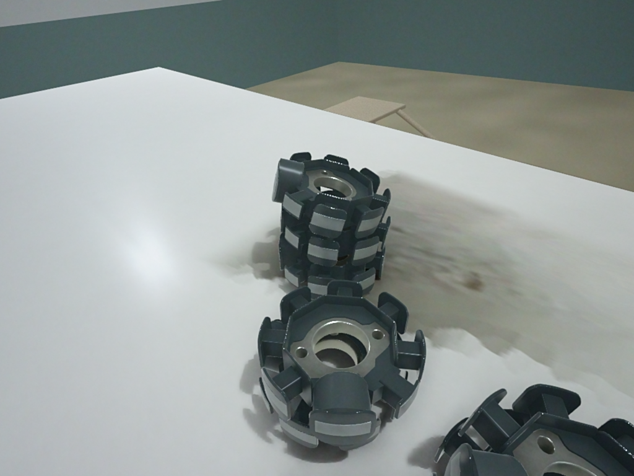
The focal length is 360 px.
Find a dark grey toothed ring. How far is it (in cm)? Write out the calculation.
Location: (300, 177)
Endpoints: (274, 177), (384, 214)
Size in pixels = sqrt((384 - 274)^2 + (214 - 177)^2) = 116 px
True size: about 7.9 cm
Distance from the camera = focal length * true size / size in pixels = 360 * 7.9 / 116 = 24.5 cm
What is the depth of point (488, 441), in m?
0.14
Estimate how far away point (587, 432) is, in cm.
13.9
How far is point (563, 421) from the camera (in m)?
0.14
